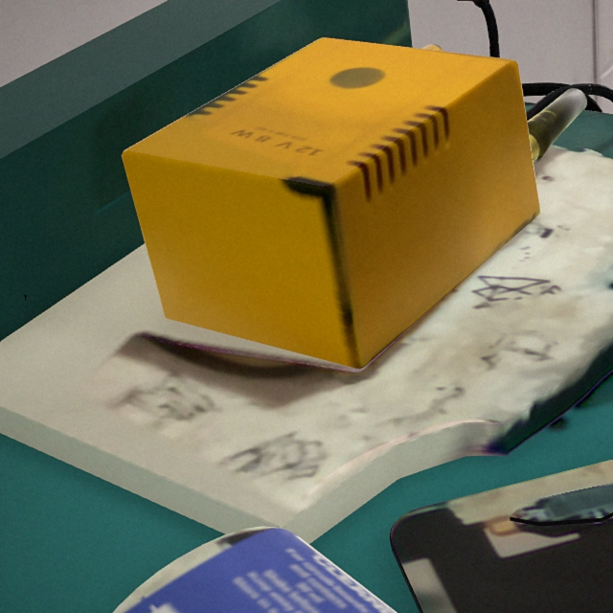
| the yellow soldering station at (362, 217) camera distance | 31.5 centimetres. |
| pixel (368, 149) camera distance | 31.7 centimetres. |
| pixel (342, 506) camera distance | 29.6 centimetres. |
